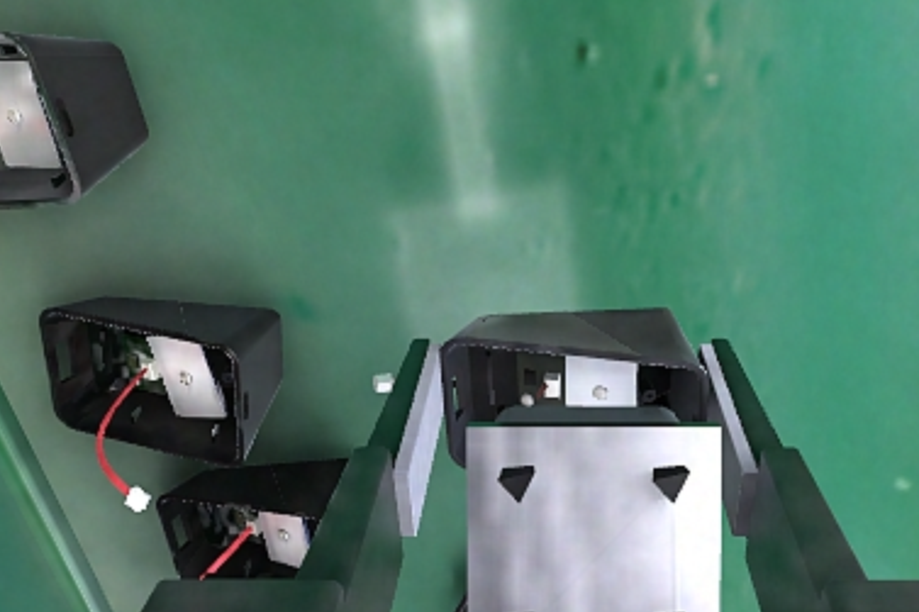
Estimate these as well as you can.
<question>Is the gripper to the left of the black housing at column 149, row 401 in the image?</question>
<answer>No.</answer>
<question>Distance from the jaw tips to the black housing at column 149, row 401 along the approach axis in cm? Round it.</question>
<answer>4 cm.</answer>
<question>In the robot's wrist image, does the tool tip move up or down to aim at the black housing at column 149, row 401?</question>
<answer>Down.</answer>
